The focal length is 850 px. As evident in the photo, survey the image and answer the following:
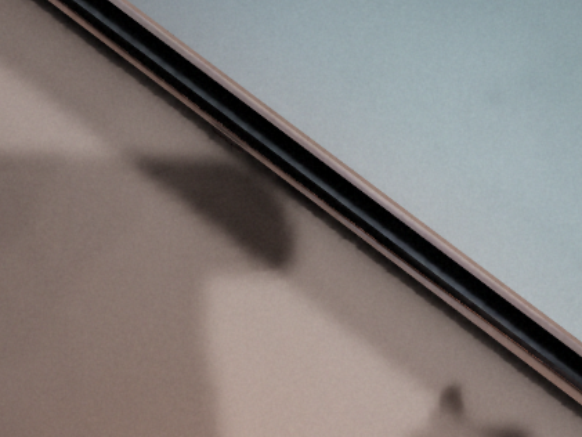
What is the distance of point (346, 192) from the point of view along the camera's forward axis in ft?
0.59

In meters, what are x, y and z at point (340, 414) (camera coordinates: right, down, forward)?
(0.010, 0.041, 0.184)

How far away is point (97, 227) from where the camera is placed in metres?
0.18

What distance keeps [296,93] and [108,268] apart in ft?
0.18

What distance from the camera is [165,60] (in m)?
0.18

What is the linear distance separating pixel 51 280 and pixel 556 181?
4.20 inches

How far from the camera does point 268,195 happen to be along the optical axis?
19.4 cm

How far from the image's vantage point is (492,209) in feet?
0.55

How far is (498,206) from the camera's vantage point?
0.555 ft

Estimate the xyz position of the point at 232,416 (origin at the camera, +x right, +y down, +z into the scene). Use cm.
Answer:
(-1.2, 4.1, 18.0)

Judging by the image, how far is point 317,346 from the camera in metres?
0.19

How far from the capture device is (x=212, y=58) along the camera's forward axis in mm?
166

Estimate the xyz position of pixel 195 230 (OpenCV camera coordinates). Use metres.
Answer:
(-0.021, 0.002, 0.189)

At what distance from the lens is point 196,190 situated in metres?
0.19
